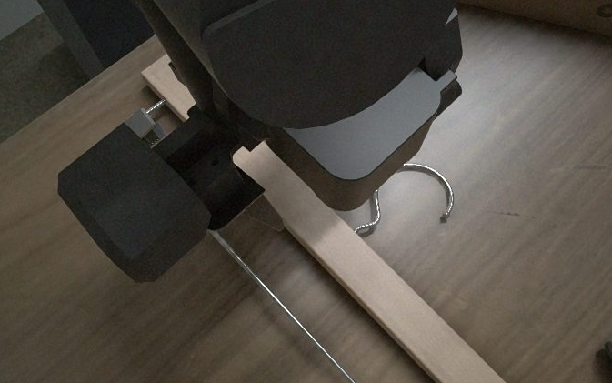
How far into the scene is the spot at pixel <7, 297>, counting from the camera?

333 millimetres

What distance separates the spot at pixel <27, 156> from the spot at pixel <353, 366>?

251 millimetres

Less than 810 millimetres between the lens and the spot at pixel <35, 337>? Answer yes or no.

yes

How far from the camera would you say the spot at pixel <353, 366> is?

325 millimetres

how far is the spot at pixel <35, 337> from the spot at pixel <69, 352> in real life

23 millimetres

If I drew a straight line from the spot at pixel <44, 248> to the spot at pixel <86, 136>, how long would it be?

80 millimetres

